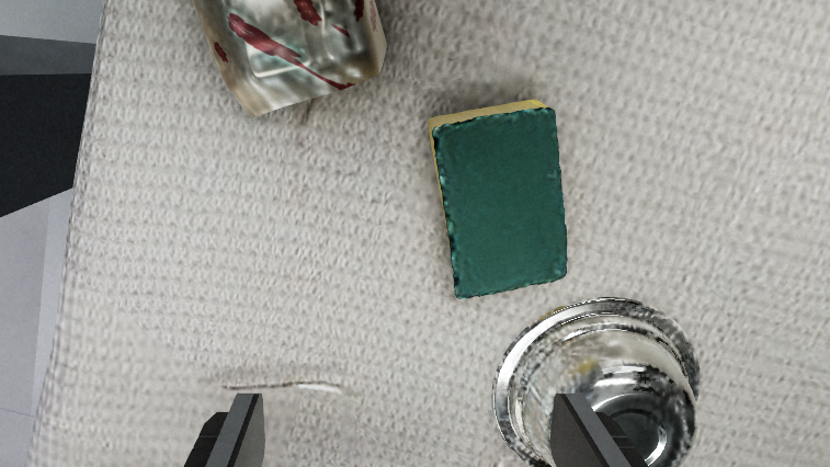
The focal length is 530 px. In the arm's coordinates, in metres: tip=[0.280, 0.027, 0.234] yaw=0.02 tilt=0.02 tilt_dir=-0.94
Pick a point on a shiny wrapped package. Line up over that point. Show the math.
Shiny wrapped package: at (316, 30)
Where the gripper would land: (386, 244)
Error right in the image ~ -0.036 m
Error up in the image ~ 0.118 m
Image right, in the arm's axes = (cos(yaw), sin(yaw)) = (cos(0.02), sin(0.02)) = (1.000, 0.020)
Image up, in the arm's axes = (-sin(yaw), cos(yaw)) = (-0.020, 1.000)
Move = error right * image right + error up * image up = -0.036 * (1.000, 0.020) + 0.118 * (-0.020, 1.000) = (-0.038, 0.117) m
New position = tip + move = (0.280, 0.027) + (-0.038, 0.117) = (0.242, 0.144) m
Length of the move = sqrt((-0.038)**2 + 0.117**2) = 0.123 m
Lined up to begin with (within 0.02 m)? 0.123 >= 0.02, so no
